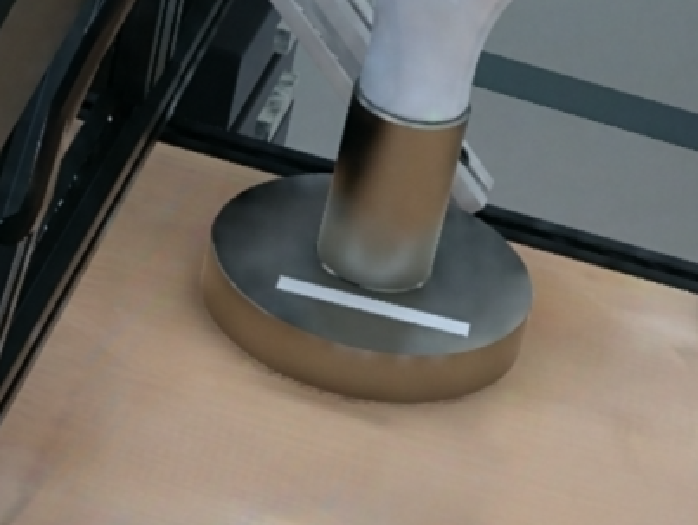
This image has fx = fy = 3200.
> Camera-to-lamp at [433, 285] range? I need it in cm. Just the number.
99.5
> Less than 200 cm from the camera: is that where the spot at [494, 435] is? (Y/N)
Y
> For this image, determine the depth of the spot at [184, 397]. I need it in cm. Just the number.
95.1
